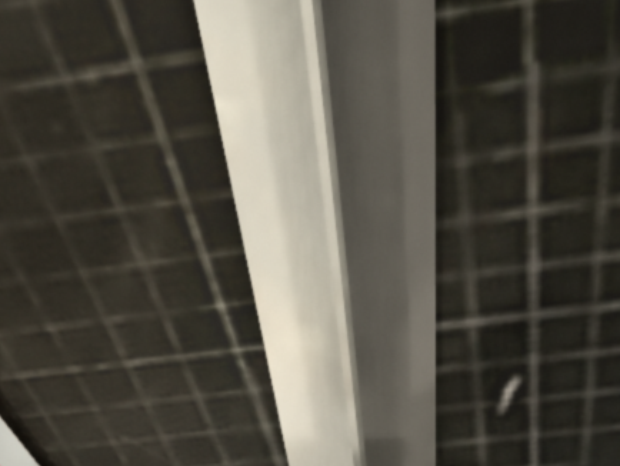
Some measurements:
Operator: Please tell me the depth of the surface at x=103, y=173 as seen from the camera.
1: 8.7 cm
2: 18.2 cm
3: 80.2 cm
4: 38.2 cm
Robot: 1
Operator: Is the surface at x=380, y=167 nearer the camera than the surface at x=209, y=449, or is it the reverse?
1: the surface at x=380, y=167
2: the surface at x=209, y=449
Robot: 1
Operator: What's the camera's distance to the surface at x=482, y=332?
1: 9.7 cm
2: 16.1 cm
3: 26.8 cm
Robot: 1
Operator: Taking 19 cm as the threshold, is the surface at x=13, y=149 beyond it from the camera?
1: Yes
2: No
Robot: 2
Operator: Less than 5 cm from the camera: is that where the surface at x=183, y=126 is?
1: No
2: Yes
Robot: 1
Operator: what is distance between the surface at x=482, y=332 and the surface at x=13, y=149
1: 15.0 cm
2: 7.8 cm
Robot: 2
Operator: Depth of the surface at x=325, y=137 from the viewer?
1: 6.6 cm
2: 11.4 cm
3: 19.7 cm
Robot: 1
